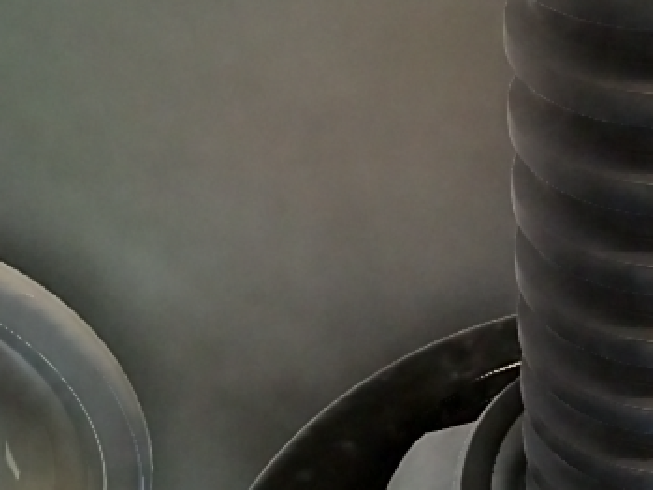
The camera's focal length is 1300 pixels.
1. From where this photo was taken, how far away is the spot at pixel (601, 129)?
about 7.6 cm
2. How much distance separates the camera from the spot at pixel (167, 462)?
about 17.1 cm
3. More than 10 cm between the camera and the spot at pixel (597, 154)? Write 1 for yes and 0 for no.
0
